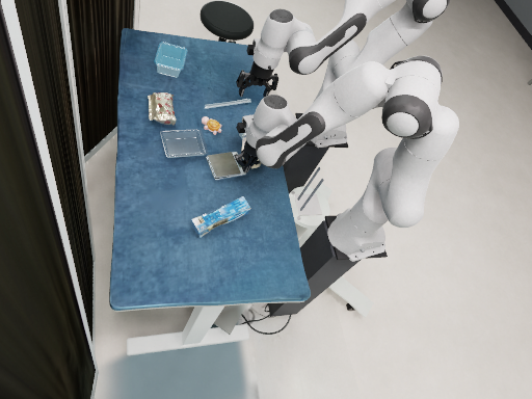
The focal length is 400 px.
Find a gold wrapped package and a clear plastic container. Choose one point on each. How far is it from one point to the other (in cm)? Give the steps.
Gold wrapped package: at (163, 111), depth ≈ 145.5 cm
Clear plastic container: at (174, 143), depth ≈ 140.5 cm
Offset in the image plane ≈ 13.2 cm
Depth offset = 145.5 − 140.5 = 5.0 cm
Straight-line distance = √(offset in the image plane² + depth offset²) = √(13.2² + 5.0²) = 14.1 cm
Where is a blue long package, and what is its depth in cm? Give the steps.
Position in the image: (212, 216)
Edges: (194, 229), (247, 202)
Size in the image = √((247 − 194)² + (229 − 202)²) = 59 px
True size ≈ 20.3 cm
Distance = focal length × true size ÷ size in the image = 400 × 20.3 ÷ 59 = 137.6 cm
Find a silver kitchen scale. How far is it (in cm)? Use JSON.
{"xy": [218, 169], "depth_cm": 142.0}
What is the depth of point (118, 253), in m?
1.177
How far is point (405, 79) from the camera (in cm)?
88.8
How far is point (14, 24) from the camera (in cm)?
32.0
